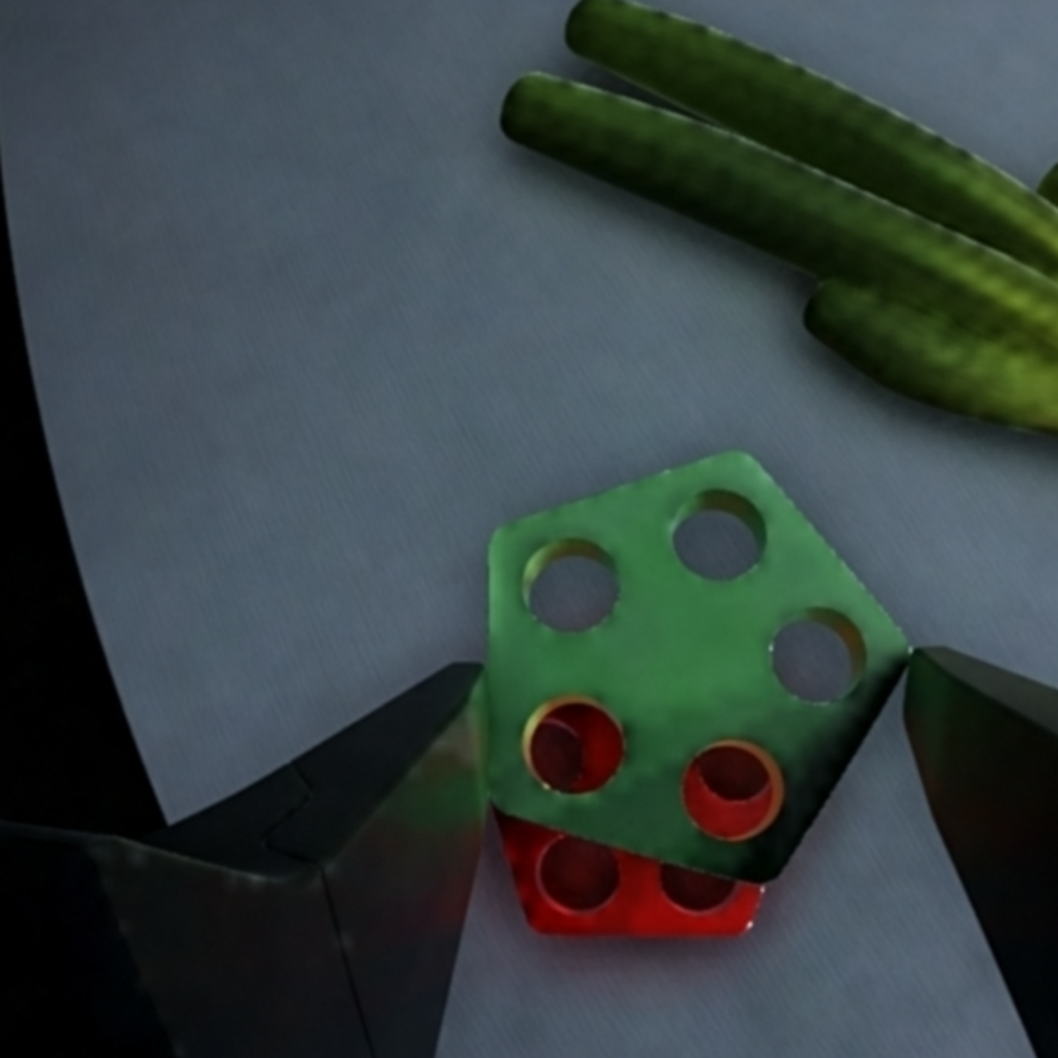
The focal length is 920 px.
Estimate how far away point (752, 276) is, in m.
0.177
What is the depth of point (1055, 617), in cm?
15.5
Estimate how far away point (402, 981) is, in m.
0.067
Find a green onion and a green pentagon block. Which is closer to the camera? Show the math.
Green onion: pixel (989, 255), depth ~ 15.4 cm
Green pentagon block: pixel (674, 624), depth ~ 10.8 cm
Depths: 10.8 < 15.4
Closer: green pentagon block
